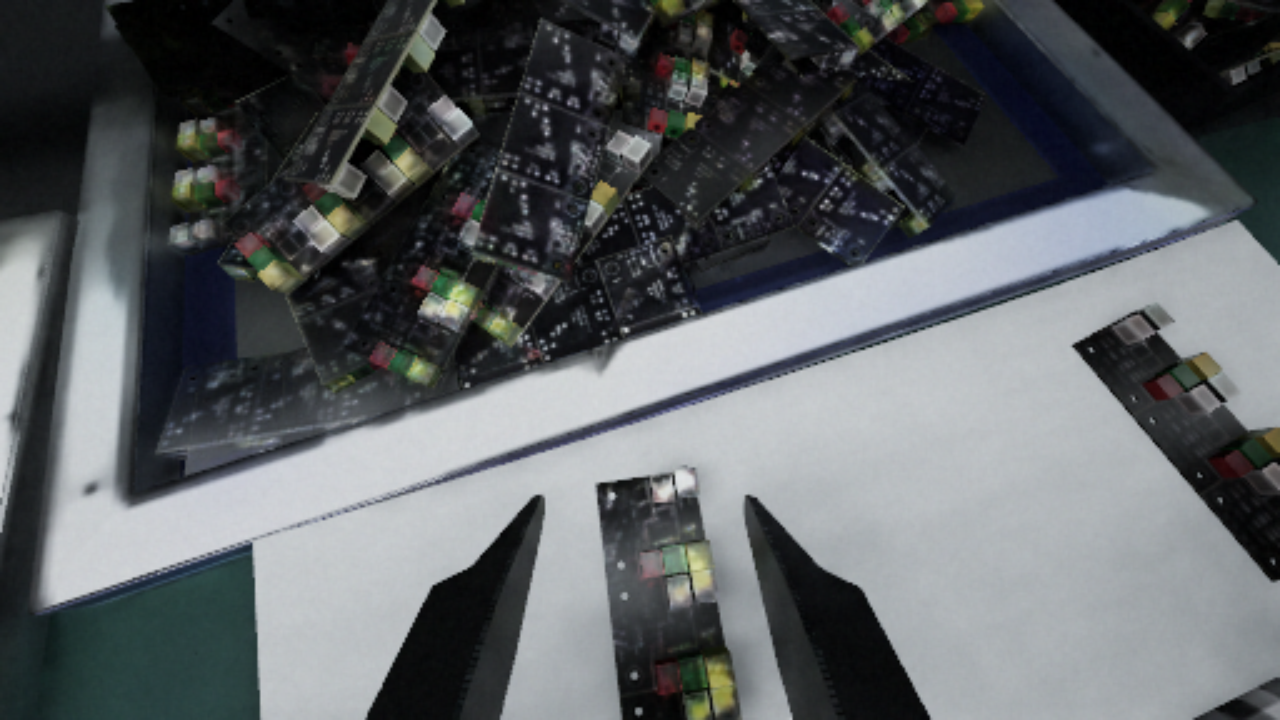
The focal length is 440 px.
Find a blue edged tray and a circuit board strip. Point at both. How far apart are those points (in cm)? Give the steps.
Blue edged tray: at (1091, 201), depth ~ 20.7 cm
Circuit board strip: at (516, 211), depth ~ 17.7 cm
Offset in the image plane ~ 26.1 cm
Depth offset = 20.7 - 17.7 = 3.0 cm
Straight-line distance = sqrt(offset in the image plane**2 + depth offset**2) = sqrt(26.1**2 + 3.0**2) = 26.3 cm
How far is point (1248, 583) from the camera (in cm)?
16.6
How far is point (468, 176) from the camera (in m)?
0.194
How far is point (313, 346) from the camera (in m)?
0.183
